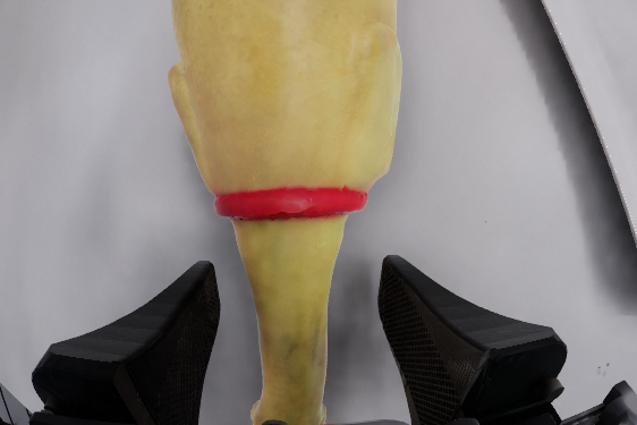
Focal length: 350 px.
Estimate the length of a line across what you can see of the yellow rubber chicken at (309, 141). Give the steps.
Actual size ≈ 6.7 cm
Opposite edges: (188, 141), (394, 141)
Size in the image = 394 − 188 = 206 px
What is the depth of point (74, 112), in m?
0.210
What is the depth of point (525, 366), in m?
0.052
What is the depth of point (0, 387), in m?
0.417
